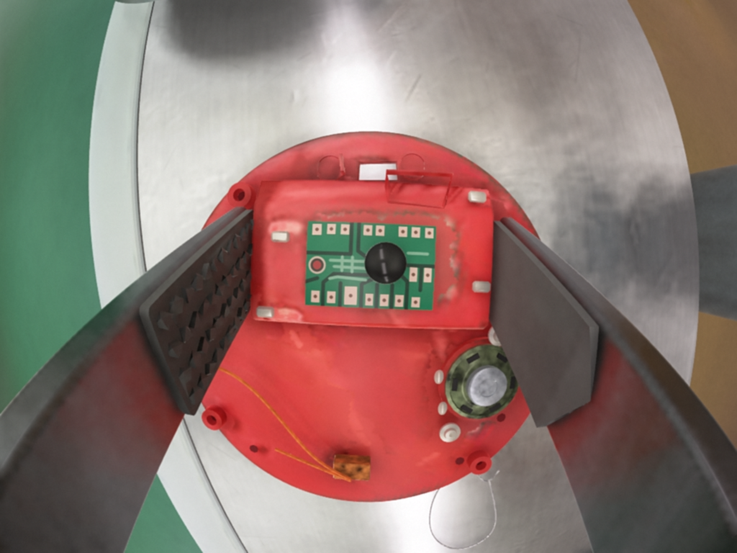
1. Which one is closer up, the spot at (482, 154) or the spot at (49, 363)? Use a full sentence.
Between the spot at (482, 154) and the spot at (49, 363), the lens is nearest to the spot at (49, 363).
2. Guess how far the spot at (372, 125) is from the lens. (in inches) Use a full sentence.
Looking through the camera, the spot at (372, 125) is about 4.8 in away.
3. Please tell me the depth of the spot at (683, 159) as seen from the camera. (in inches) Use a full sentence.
From the lens, the spot at (683, 159) is about 4.4 in away.
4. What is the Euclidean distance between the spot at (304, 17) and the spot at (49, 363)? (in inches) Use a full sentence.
Between the spot at (304, 17) and the spot at (49, 363), the distance is 6.4 in.
